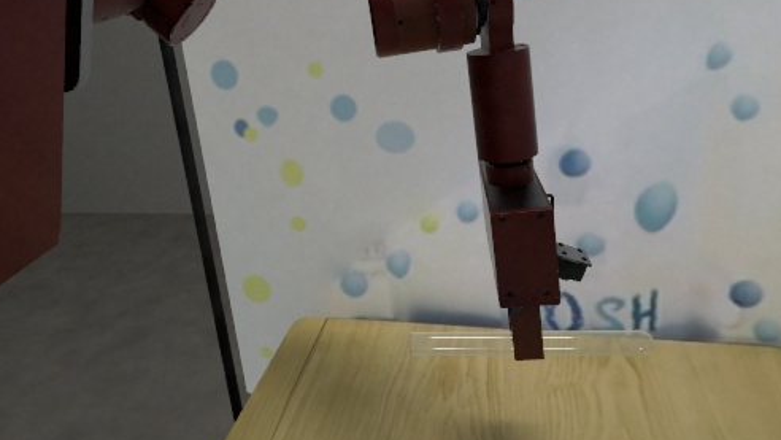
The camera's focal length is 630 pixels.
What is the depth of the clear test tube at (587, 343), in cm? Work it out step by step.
Actual size ~ 8.7 cm
Endpoints: (542, 343), (653, 343)
Size in pixels = 653 - 542 = 111 px
Distance from the camera = focal length * actual size / size in pixels = 630 * 8.7 / 111 = 49.4 cm
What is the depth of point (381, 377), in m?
0.743
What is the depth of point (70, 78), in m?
0.533
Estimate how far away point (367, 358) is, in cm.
78.0
